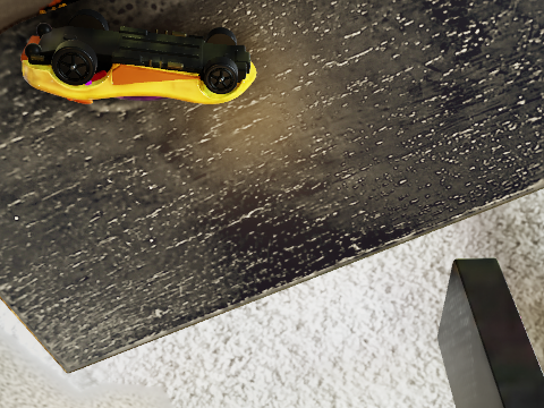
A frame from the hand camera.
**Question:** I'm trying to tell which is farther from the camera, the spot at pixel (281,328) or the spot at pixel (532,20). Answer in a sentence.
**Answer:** Out of the spot at pixel (281,328) and the spot at pixel (532,20), the one further from the camera is the spot at pixel (281,328).

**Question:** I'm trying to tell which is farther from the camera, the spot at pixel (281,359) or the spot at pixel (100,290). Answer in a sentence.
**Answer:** Out of the spot at pixel (281,359) and the spot at pixel (100,290), the one further from the camera is the spot at pixel (281,359).

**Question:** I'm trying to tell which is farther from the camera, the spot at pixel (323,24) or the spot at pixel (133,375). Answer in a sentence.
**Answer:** Out of the spot at pixel (323,24) and the spot at pixel (133,375), the one further from the camera is the spot at pixel (133,375).

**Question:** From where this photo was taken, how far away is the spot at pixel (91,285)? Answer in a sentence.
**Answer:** The camera is separated from the spot at pixel (91,285) by 11.6 inches.

